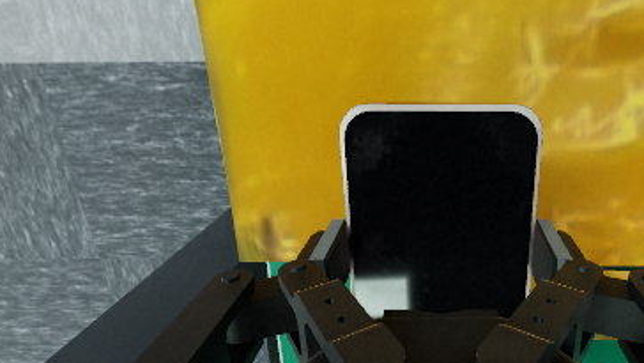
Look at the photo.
Which is at a greater distance from the camera, point (453, 236) or point (600, 195)?

point (600, 195)

Judging by depth only, is point (475, 231) nearer to the viewer than point (216, 298)?

no

How much distance separates the camera from point (153, 154) in inches? Leave out the unit.

47.2

